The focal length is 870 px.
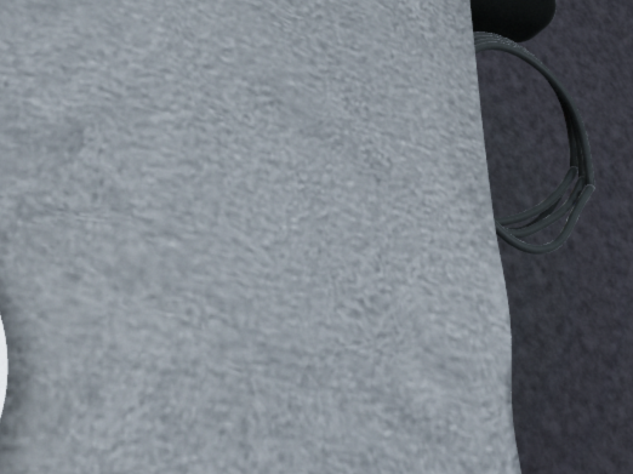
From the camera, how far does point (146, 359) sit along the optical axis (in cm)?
26.5

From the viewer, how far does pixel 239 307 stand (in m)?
0.29

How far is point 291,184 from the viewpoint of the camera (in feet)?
1.03

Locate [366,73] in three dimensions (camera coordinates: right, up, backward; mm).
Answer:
(20, 66, -353)

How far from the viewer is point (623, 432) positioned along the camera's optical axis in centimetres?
133.6

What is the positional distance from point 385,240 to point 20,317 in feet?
0.45

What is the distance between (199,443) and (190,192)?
0.08 metres

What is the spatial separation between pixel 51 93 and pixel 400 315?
14.5cm

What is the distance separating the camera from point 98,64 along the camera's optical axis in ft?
0.97

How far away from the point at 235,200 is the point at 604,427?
114.7 centimetres

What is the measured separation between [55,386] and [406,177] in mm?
159

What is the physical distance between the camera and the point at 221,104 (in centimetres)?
31.3

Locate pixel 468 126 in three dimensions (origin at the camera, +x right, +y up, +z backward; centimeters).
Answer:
(6.3, 4.6, -36.9)

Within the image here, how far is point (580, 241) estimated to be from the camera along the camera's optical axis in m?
1.44

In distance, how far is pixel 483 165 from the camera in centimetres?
36.4

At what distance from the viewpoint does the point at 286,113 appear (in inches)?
12.83

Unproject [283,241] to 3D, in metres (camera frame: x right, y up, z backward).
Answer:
(-0.012, -0.001, -0.304)
